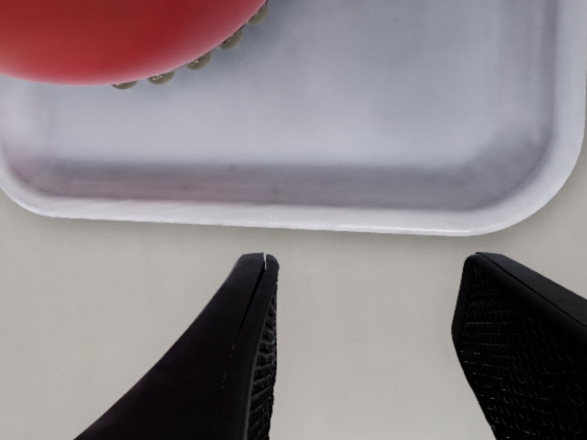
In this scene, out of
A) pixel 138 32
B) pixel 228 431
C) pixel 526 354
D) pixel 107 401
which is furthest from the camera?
pixel 107 401

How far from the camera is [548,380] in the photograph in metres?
0.058

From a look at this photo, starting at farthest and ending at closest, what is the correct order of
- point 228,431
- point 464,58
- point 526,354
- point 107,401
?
point 107,401, point 464,58, point 526,354, point 228,431

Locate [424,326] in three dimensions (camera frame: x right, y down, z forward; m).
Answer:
(0.041, 0.033, 0.132)

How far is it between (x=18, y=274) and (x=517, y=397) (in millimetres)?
169

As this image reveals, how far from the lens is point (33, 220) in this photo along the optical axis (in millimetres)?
155

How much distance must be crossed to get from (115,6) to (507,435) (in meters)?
0.100

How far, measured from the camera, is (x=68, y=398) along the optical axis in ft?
0.506

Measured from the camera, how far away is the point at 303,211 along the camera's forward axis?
0.124m

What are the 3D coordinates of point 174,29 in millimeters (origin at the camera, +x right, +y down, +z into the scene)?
(-26, -42, 88)

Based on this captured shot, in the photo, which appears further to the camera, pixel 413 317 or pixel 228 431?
pixel 413 317

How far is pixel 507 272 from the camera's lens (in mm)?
70

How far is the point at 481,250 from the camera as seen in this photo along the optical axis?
0.129 meters

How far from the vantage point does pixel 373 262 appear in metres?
0.134

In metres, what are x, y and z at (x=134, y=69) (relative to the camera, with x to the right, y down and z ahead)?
(-0.040, -0.038, 0.099)

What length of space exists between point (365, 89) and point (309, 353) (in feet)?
0.290

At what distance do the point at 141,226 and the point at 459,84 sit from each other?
0.117 meters

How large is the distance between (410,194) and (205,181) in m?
0.066

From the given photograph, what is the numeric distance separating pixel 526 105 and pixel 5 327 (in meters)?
0.198

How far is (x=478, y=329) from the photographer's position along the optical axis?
7.5 cm

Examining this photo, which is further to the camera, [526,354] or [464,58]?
[464,58]

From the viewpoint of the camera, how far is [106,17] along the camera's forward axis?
0.075 meters

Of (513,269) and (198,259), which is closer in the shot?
(513,269)
